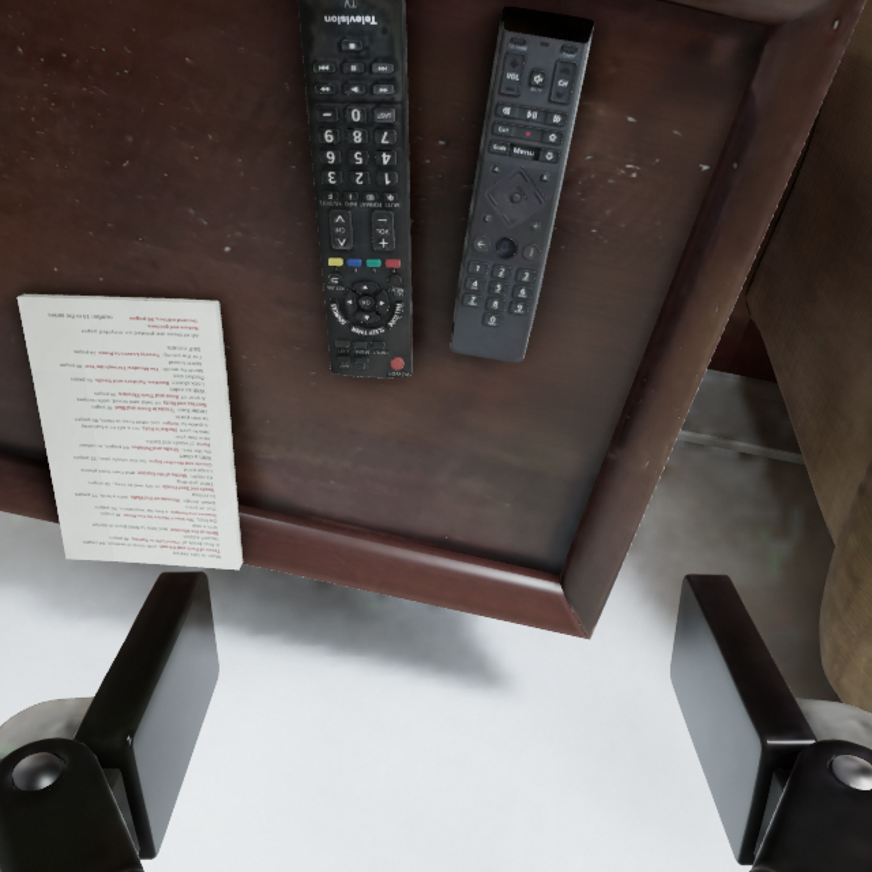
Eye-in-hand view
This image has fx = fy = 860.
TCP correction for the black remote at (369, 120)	Left by 3.5 centimeters; up by 4.5 centimeters
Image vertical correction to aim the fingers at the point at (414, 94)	Up
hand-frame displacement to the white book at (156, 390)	Left by 17.8 centimeters; down by 12.0 centimeters; forward by 38.3 centimeters
